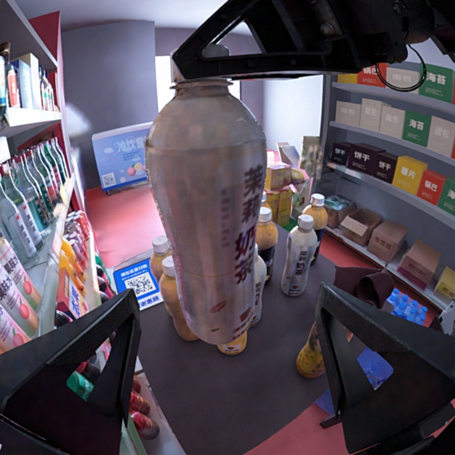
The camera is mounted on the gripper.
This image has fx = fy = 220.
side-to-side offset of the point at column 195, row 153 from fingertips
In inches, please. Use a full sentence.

The off-center distance of the point at column 195, row 153 from the gripper centerline is 0.5 in to the left.

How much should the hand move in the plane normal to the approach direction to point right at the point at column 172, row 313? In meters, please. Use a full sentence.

In the tool frame, pointing the fingers straight at the point at column 172, row 313 calls for a shift of 0.096 m to the left and 0.245 m down.

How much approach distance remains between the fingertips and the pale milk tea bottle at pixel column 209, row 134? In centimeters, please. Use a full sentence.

The forward distance from the fingertips along the approach axis to the pale milk tea bottle at pixel column 209, row 134 is 2.1 cm.

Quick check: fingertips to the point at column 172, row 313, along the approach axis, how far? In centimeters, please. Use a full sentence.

Only counting the approach direction, the point at column 172, row 313 is forward of the fingertip plane by 20.8 cm.

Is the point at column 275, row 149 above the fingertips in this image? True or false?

True.

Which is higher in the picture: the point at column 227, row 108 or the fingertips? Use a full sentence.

The point at column 227, row 108 is higher in the picture.

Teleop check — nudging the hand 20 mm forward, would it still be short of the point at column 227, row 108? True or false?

True.

